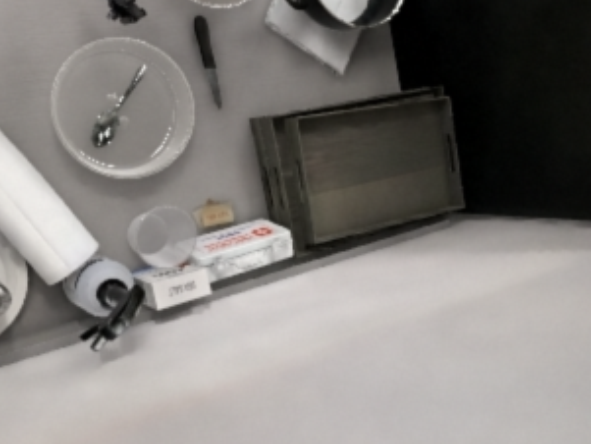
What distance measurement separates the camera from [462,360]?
827 mm

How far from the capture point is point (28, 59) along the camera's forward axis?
4.247 feet

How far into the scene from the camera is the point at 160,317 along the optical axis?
4.343 ft

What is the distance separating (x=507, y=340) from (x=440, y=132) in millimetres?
856

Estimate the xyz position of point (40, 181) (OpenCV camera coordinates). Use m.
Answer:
(-0.425, -0.069, 1.235)

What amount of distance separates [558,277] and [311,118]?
2.040 feet

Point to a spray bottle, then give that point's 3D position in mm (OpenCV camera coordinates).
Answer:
[75, 281], at (-368, 100, 1245)

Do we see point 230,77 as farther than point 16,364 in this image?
Yes

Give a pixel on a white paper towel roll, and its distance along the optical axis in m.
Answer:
[42,221], 1.218 m

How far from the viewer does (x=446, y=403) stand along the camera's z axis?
72.3 centimetres

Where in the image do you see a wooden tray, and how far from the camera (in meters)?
(385, 146), 1.565 meters

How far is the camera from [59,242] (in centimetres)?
123.3

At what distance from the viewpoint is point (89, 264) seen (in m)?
1.251

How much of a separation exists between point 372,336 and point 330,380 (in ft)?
0.467

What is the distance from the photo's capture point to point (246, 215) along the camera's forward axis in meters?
1.501

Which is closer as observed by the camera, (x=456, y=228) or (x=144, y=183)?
(x=144, y=183)

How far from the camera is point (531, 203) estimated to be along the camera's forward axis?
148.3cm

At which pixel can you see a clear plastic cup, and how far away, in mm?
(171,230), 1409 mm

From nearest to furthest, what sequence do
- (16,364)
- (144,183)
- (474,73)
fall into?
(16,364), (144,183), (474,73)

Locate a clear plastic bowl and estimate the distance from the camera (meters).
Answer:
(144, 146), 1.394 meters

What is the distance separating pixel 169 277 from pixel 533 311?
0.617 m

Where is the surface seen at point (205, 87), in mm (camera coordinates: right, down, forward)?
(-179, -270, 1448)
